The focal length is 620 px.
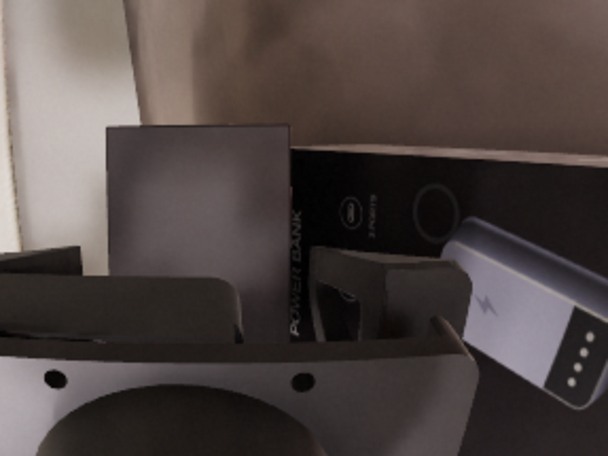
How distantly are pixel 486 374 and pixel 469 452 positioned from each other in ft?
0.090

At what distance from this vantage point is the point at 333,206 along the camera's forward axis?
221 millimetres

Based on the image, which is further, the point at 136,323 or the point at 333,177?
the point at 333,177

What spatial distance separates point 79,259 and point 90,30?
342 millimetres

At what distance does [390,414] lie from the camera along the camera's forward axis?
0.103 metres

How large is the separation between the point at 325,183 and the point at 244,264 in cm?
4.7

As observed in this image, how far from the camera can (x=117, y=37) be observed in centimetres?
48.0

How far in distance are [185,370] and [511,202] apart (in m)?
0.106

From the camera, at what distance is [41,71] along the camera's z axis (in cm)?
43.3

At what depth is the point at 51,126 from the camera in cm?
43.1

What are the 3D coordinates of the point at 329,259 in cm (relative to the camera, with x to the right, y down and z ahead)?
(0.7, 0.9, 17.3)

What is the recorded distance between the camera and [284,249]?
0.197 m

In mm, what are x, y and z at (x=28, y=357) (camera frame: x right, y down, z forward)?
(-43, 21, 90)

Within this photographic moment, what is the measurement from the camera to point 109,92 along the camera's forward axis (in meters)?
0.466

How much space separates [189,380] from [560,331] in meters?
0.105

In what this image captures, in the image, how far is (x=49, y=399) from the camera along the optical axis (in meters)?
0.094

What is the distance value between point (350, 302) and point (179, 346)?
12.6 cm

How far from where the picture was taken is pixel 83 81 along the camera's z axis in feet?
1.489

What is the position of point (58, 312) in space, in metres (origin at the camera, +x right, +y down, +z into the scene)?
(-0.045, 0.016, 0.107)
